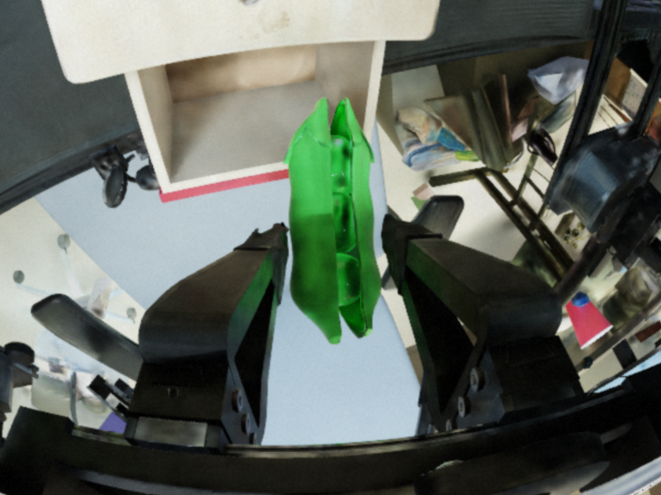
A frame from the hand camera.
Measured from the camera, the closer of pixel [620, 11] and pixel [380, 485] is pixel [380, 485].
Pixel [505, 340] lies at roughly 7.3 cm from the camera.
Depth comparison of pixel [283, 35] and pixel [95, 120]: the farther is pixel [95, 120].
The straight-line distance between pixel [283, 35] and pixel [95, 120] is 18.1 cm.
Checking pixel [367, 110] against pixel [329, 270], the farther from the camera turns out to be pixel [367, 110].
